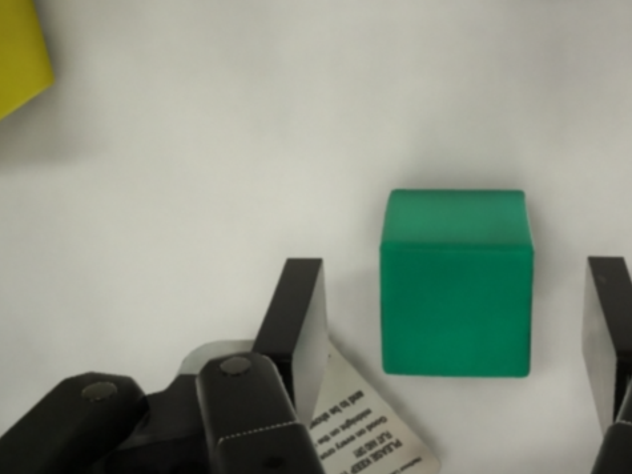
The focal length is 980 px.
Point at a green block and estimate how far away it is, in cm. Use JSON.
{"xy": [474, 288], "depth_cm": 18.4}
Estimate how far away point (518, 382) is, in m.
0.23
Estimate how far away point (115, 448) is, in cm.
13.6
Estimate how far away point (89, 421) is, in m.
0.13
